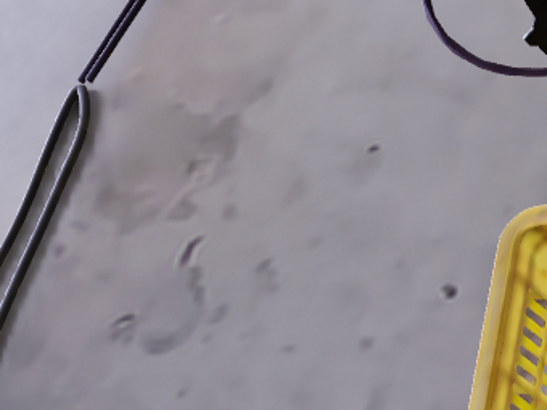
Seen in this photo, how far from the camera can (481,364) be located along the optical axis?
245.6cm

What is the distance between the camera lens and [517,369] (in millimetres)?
2509

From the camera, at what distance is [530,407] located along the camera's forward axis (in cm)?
248.7

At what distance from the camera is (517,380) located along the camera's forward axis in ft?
8.118
